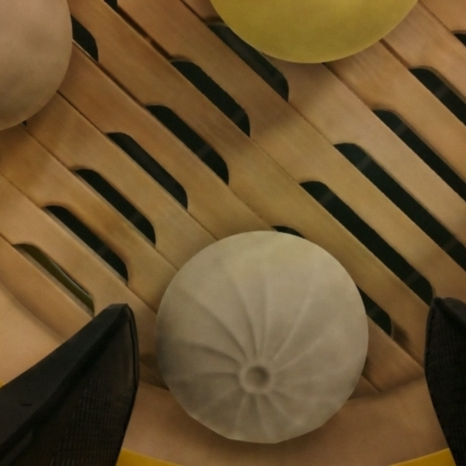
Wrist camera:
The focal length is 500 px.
<question>In the direction the gripper is pointing, how far off is the surface at <328, 15>?</question>
<answer>The surface at <328, 15>: 1.2 centimetres.</answer>
<question>The surface at <328, 15> is the target. How far do I shift sideways and vertically to align?</question>
<answer>0.9 centimetres right and 6.9 centimetres up, roughly.</answer>
